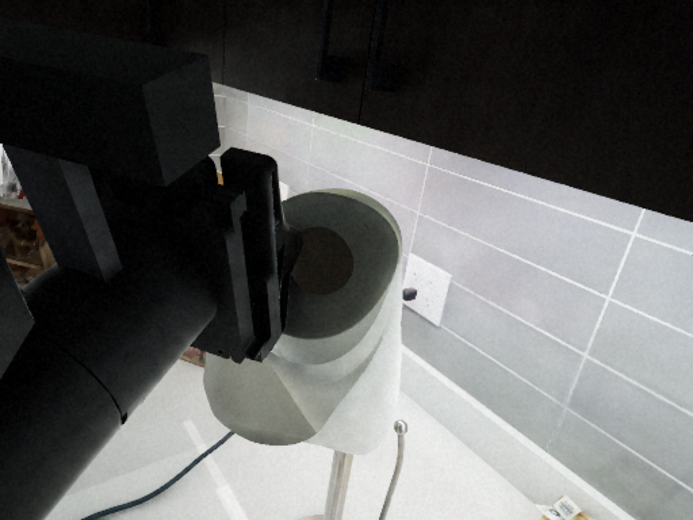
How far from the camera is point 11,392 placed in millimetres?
123

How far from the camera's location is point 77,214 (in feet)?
0.446

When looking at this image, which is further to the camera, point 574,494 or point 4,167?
point 4,167

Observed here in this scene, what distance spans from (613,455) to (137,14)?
4.350 feet

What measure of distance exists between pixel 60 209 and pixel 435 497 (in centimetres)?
83.6

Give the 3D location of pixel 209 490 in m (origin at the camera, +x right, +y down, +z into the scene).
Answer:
(-0.226, 0.380, 0.761)

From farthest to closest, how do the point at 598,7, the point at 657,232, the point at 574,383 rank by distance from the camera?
the point at 574,383, the point at 657,232, the point at 598,7

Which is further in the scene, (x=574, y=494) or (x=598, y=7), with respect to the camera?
(x=574, y=494)

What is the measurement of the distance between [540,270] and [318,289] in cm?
53.9

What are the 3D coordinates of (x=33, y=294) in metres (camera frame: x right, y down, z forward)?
(-0.099, 0.011, 0.146)

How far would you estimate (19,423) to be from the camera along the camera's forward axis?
122 millimetres

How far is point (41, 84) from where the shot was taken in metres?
0.109

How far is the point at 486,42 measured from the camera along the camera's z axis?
42.3 cm

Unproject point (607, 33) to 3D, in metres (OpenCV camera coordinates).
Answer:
(0.194, -0.169, 0.344)

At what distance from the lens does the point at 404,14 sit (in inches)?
19.57

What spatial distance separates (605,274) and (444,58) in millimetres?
431

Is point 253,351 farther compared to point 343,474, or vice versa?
point 343,474

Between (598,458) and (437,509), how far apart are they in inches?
10.83

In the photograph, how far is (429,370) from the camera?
39.11 inches

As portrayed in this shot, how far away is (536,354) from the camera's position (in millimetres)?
800

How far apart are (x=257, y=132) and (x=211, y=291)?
1393mm

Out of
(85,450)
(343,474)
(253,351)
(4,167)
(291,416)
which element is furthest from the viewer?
(4,167)

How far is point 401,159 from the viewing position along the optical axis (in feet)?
3.271
